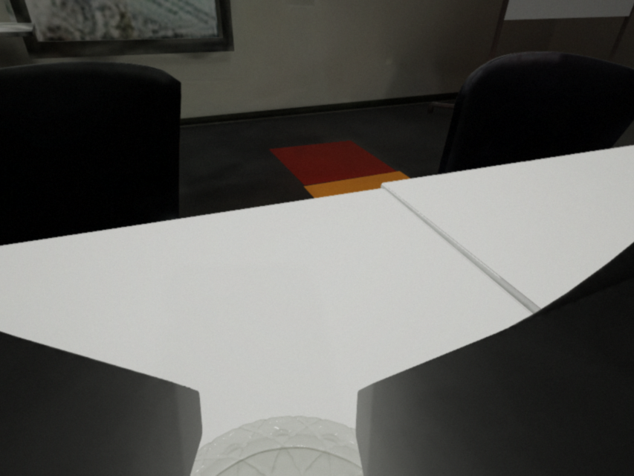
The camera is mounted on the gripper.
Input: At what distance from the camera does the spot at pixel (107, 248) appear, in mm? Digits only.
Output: 302
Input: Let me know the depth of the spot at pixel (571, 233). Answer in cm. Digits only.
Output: 34.3
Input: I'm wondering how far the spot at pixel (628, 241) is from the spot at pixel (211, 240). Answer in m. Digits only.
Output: 0.348
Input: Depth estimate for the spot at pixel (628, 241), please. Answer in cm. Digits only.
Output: 33.5
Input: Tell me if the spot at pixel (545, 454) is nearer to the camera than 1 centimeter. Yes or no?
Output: No
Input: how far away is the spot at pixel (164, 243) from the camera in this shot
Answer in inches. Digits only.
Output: 12.2
